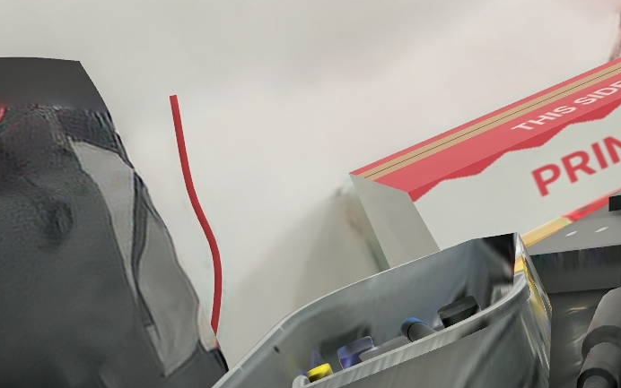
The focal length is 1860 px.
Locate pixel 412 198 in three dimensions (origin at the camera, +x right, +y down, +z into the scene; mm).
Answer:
(95, 4, 1740)

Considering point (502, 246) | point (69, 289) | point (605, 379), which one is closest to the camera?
point (605, 379)

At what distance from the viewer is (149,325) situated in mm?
1664

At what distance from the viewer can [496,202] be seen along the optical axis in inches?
69.12

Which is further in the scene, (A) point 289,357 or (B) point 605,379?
(A) point 289,357

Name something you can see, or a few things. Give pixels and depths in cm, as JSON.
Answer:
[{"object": "long screwdriver", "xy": [616, 341], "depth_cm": 53.9}]

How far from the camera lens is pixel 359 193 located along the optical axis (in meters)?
1.869

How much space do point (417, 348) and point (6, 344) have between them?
1073 millimetres

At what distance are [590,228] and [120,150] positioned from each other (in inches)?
41.90

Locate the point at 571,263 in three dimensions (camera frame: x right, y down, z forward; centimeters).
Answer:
(9.5, 2.6, 67.8)

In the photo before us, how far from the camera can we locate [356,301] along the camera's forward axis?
0.725 m

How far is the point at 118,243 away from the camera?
165.4cm

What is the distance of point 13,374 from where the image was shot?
5.148 ft

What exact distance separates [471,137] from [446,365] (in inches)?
52.16

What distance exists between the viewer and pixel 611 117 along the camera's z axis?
1.821 m

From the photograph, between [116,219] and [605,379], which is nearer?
[605,379]

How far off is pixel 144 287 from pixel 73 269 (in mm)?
96

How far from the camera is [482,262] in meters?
0.703
